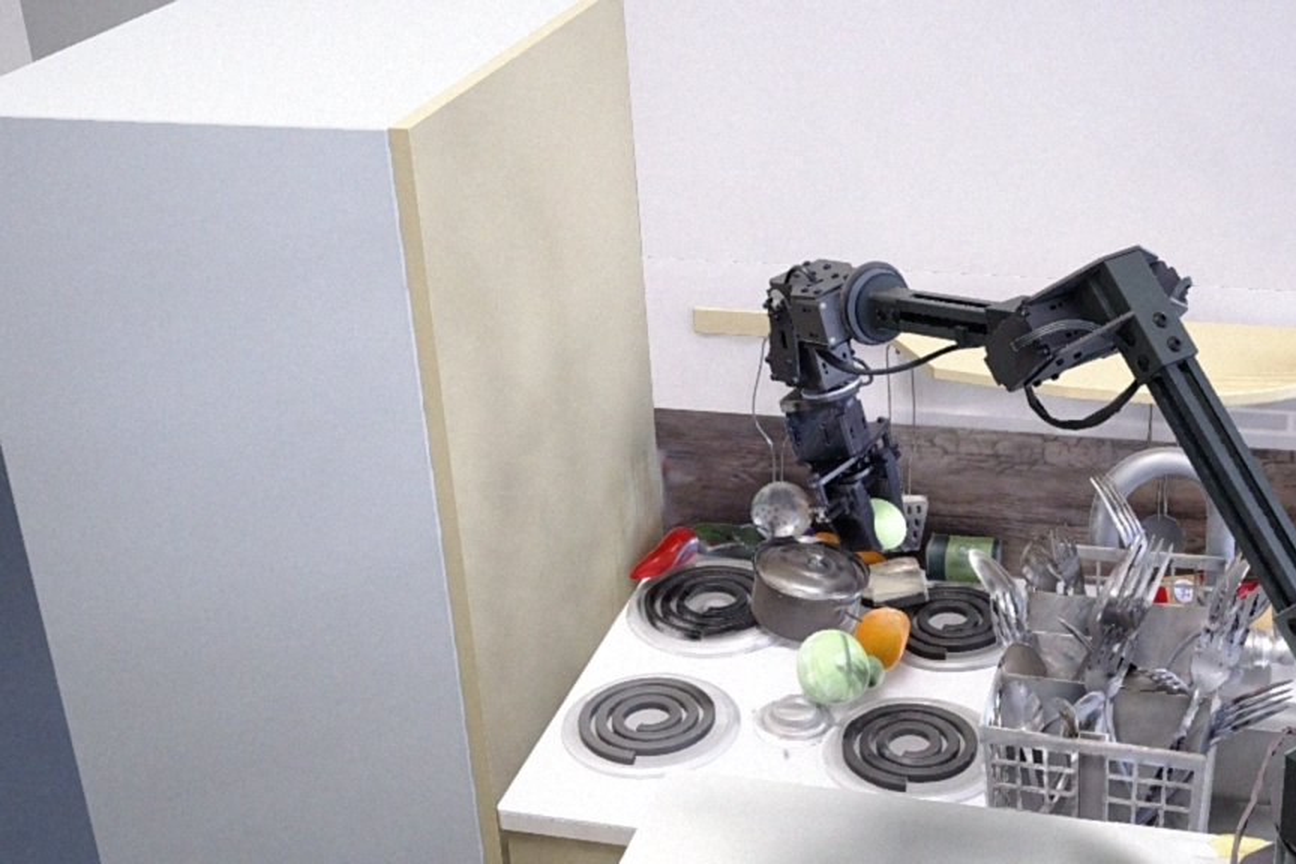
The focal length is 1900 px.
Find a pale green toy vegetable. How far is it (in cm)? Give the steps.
Location: (819, 660)
Opposite edges: (804, 643), (861, 694)
Size in the image = sqrt((861 - 804)**2 + (694 - 643)**2) = 76 px
Physical size ~ 5.5 cm
Distance from the camera = focal length * physical size / size in the image = 1900 * 5.5 / 76 = 137.5 cm
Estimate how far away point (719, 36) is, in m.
1.41
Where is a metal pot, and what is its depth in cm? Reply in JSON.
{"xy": [830, 615], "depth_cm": 144.0}
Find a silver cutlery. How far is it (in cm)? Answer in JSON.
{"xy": [1115, 612], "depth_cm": 120.5}
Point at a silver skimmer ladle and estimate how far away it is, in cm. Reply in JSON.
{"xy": [786, 503], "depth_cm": 153.6}
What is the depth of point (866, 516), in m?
1.21
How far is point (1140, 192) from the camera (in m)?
1.38
